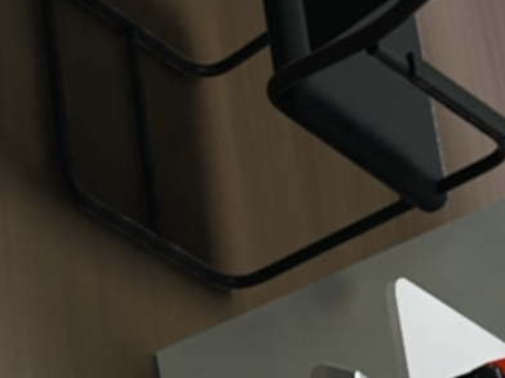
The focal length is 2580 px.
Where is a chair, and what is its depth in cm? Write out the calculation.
Pixel: (318, 19)
Edges: (55, 143), (462, 87)
Span in pixels = √((462 − 55)² + (143 − 87)²) = 411 px
Actual span ≈ 69.7 cm
Depth = focal length × actual span / span in pixels = 2580 × 69.7 / 411 = 437.5 cm
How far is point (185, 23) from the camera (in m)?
4.805
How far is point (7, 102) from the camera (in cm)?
415.4
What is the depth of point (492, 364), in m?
3.080
